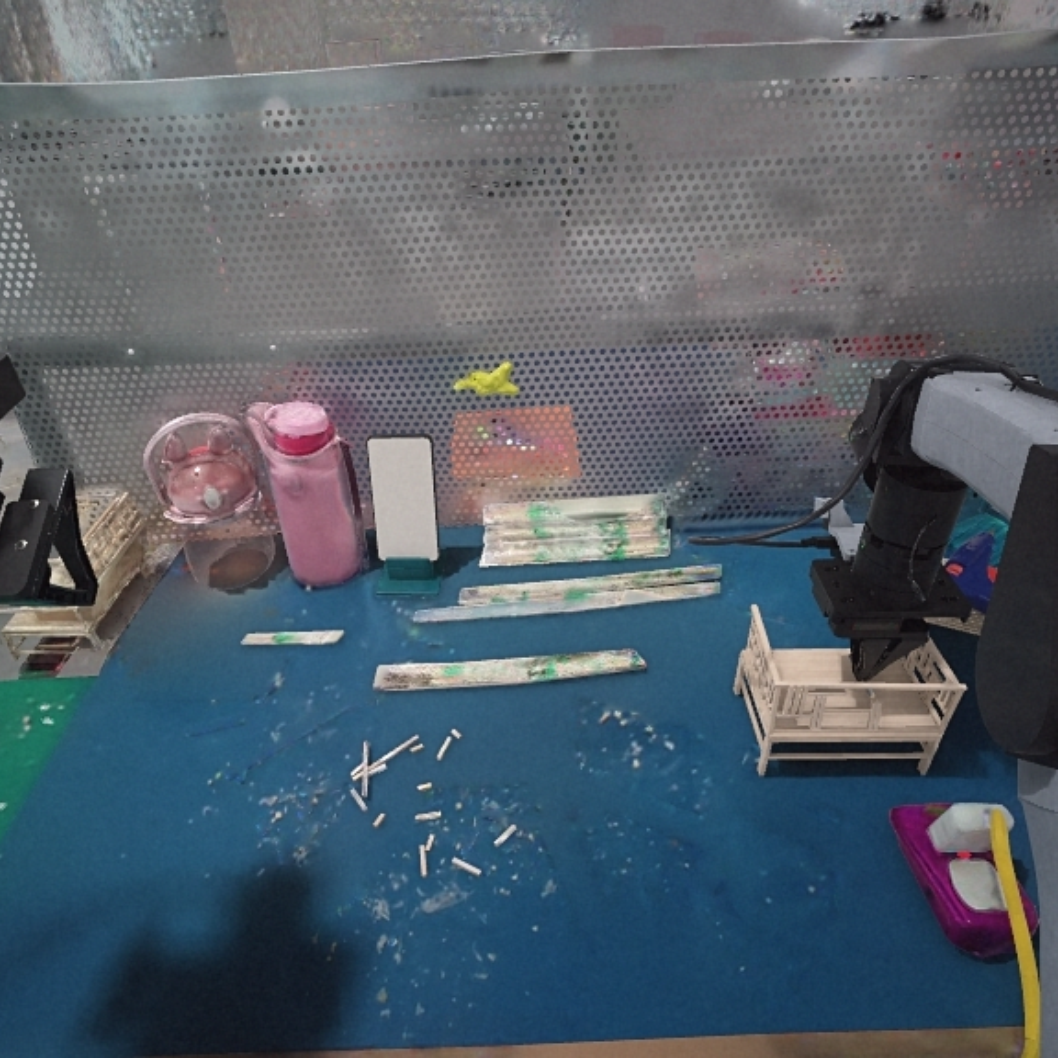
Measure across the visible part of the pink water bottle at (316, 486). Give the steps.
Real size: about 9.2 cm
Opposite edges: (274, 501), (354, 473)
Apparent size = sqrt((354 - 274)^2 + (501 - 473)^2) = 85 px
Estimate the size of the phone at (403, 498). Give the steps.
Real size: about 14.2 cm
Opposite edges: (399, 433), (407, 556)
Apparent size = sqrt((407 - 399)^2 + (556 - 433)^2) = 123 px
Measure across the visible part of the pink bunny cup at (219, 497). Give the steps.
Real size: about 10.5 cm
Opposite edges: (169, 519), (260, 481)
Apparent size = sqrt((260 - 169)^2 + (519 - 481)^2) = 99 px
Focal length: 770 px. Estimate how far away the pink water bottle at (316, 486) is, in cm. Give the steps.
Distance from the camera = focal length * real size / apparent size = 770 * 9.2 / 85 = 83.3 cm
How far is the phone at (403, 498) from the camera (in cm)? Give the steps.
Distance from the camera = focal length * real size / apparent size = 770 * 14.2 / 123 = 88.9 cm
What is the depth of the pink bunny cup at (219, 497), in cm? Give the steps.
Distance from the camera = focal length * real size / apparent size = 770 * 10.5 / 99 = 81.7 cm
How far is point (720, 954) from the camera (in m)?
0.538
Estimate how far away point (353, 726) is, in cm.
72.0
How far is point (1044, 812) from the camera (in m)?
0.312
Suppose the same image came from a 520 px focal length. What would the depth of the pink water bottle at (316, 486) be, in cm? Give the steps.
Distance from the camera = focal length * real size / apparent size = 520 * 9.2 / 85 = 56.3 cm
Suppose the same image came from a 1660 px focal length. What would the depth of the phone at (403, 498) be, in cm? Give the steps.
Distance from the camera = focal length * real size / apparent size = 1660 * 14.2 / 123 = 191.6 cm
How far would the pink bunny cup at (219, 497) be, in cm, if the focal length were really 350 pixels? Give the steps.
Distance from the camera = focal length * real size / apparent size = 350 * 10.5 / 99 = 37.1 cm
